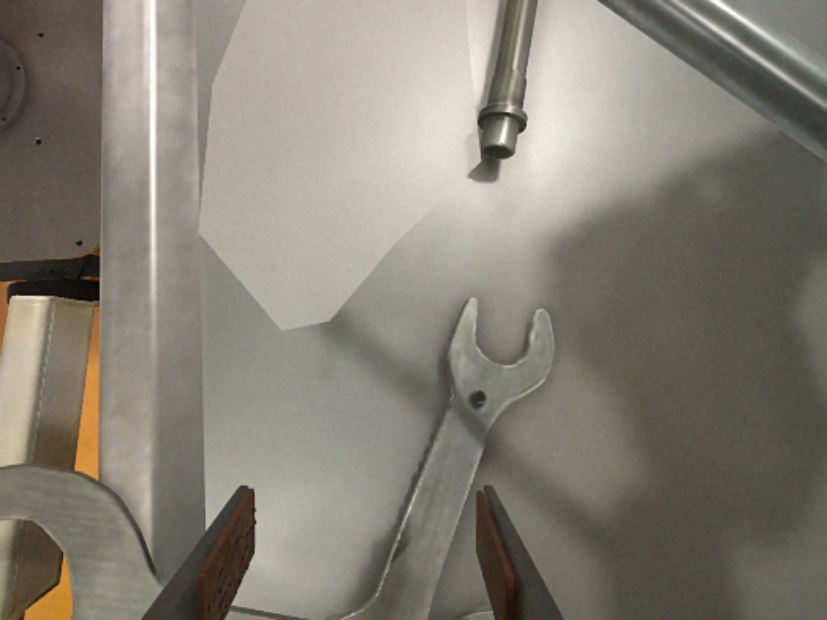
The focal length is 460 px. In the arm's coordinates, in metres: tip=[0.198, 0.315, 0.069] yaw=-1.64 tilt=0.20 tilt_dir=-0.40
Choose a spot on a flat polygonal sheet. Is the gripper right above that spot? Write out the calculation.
Flat polygonal sheet: pixel (332, 92)
Where the gripper would land: (364, 455)
Offset right in the image ≈ -0.022 m
Offset up in the image ≈ 0.224 m
Image right, in the arm's axes = (cos(yaw), sin(yaw)) = (cos(-1.64), sin(-1.64)) = (-0.069, -0.998)
Image up, in the arm's axes = (-sin(yaw), cos(yaw)) = (0.998, -0.069)
Move = offset right × image right + offset up × image up = -0.022 × (-0.069, -0.998) + 0.224 × (0.998, -0.069) = (0.225, 0.006) m
Target = tip + move = (0.198, 0.315) + (0.225, 0.006) = (0.423, 0.321) m
Distance to move = √(0.225² + 0.006²) = 0.225 m
Lined up (within 0.02 m)? 0.225 ≥ 0.02, so no
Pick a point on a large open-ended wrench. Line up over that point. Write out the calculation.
Large open-ended wrench: pixel (101, 571)
Where the gripper would land: (364, 455)
Offset right in the image ≈ -0.131 m
Offset up in the image ≈ -0.047 m
Image right, in the arm's axes = (cos(yaw), sin(yaw)) = (cos(-1.64), sin(-1.64)) = (-0.069, -0.998)
Image up, in the arm's axes = (-sin(yaw), cos(yaw)) = (0.998, -0.069)
Move = offset right × image right + offset up × image up = -0.131 × (-0.069, -0.998) + (-0.047) × (0.998, -0.069) = (-0.038, 0.134) m
Target = tip + move = (0.198, 0.315) + (-0.038, 0.134) = (0.160, 0.449) m
Distance to move = √((-0.038)² + 0.134²) = 0.139 m
Lined up before moving (within 0.02 m)? 0.139 ≥ 0.02, so no
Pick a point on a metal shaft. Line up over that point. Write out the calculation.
Metal shaft: pixel (508, 83)
Where the gripper would land: (364, 455)
Offset right in the image ≈ 0.084 m
Offset up in the image ≈ 0.220 m
Image right, in the arm's axes = (cos(yaw), sin(yaw)) = (cos(-1.64), sin(-1.64)) = (-0.069, -0.998)
Image up, in the arm's axes = (-sin(yaw), cos(yaw)) = (0.998, -0.069)
Move = offset right × image right + offset up × image up = 0.084 × (-0.069, -0.998) + 0.220 × (0.998, -0.069) = (0.214, -0.099) m
Target = tip + move = (0.198, 0.315) + (0.214, -0.099) = (0.412, 0.216) m
Distance to move = √(0.214² + (-0.099)²) = 0.236 m
Lined up before moving (within 0.02 m)? 0.236 ≥ 0.02, so no
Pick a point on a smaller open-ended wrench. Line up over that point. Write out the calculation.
Smaller open-ended wrench: pixel (415, 551)
Where the gripper would land: (364, 455)
Offset right in the image ≈ 0.027 m
Offset up in the image ≈ -0.045 m
Image right, in the arm's axes = (cos(yaw), sin(yaw)) = (cos(-1.64), sin(-1.64)) = (-0.069, -0.998)
Image up, in the arm's axes = (-sin(yaw), cos(yaw)) = (0.998, -0.069)
Move = offset right × image right + offset up × image up = 0.027 × (-0.069, -0.998) + (-0.045) × (0.998, -0.069) = (-0.047, -0.024) m
Target = tip + move = (0.198, 0.315) + (-0.047, -0.024) = (0.151, 0.291) m
Distance to move = √((-0.047)² + (-0.024)²) = 0.053 m
Lined up before moving (within 0.02 m)? 0.053 ≥ 0.02, so no
